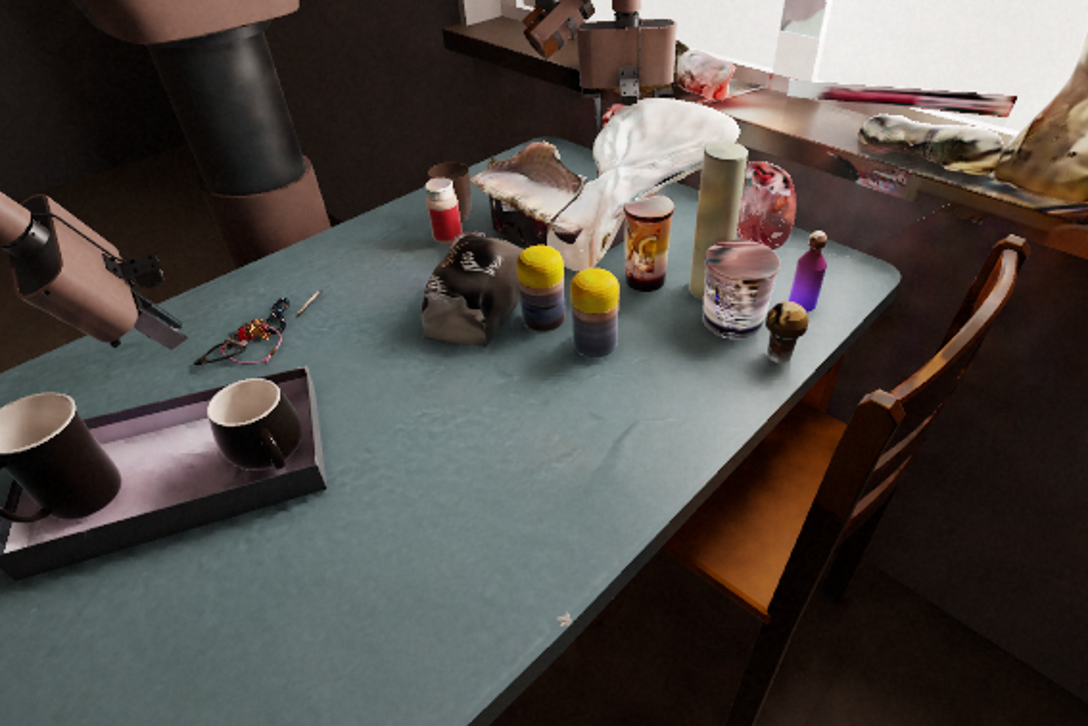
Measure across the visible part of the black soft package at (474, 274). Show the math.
True span ≈ 15.0 cm
Endpoints: (465, 343), (480, 236)
Apparent span = sqrt((480 - 465)^2 + (343 - 236)^2) = 108 px
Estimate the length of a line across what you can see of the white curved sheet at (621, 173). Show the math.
True span ≈ 29.9 cm
Endpoints: (546, 241), (699, 105)
Apparent span = sqrt((699 - 546)^2 + (241 - 105)^2) = 205 px
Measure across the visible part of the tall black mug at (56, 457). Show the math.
True span ≈ 12.6 cm
Endpoints: (56, 394), (56, 518)
Apparent span = 518 - 394 = 124 px
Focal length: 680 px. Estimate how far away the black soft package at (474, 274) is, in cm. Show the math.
Distance from the camera = focal length * true span / apparent span = 680 * 15.0 / 108 = 94.4 cm
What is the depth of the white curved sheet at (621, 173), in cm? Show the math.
Distance from the camera = focal length * true span / apparent span = 680 * 29.9 / 205 = 99.2 cm
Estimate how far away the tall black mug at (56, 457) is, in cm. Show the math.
Distance from the camera = focal length * true span / apparent span = 680 * 12.6 / 124 = 69.1 cm
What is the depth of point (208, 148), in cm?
102.3
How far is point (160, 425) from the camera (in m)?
0.787
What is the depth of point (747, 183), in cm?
101.9
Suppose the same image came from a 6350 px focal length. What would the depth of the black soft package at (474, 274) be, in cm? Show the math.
Distance from the camera = focal length * true span / apparent span = 6350 * 15.0 / 108 = 881.9 cm
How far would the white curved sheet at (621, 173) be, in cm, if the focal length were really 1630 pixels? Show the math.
Distance from the camera = focal length * true span / apparent span = 1630 * 29.9 / 205 = 237.7 cm
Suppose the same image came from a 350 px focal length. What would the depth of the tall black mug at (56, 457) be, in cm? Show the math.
Distance from the camera = focal length * true span / apparent span = 350 * 12.6 / 124 = 35.6 cm
